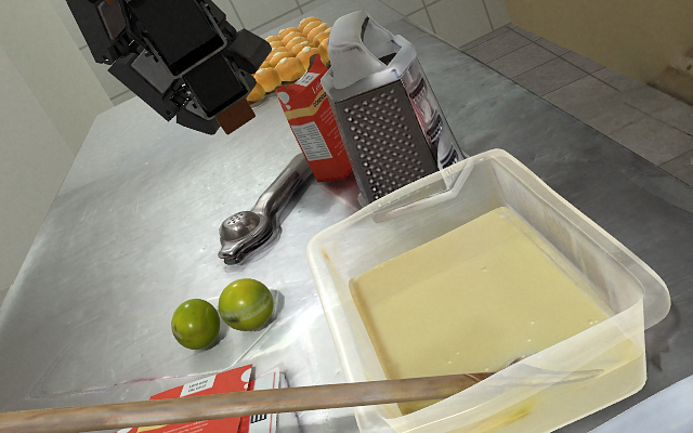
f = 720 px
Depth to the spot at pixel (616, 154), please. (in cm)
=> 67.6 centimeters
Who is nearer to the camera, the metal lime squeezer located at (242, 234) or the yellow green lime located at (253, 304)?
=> the yellow green lime
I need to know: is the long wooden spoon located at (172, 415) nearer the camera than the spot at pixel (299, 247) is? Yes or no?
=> yes
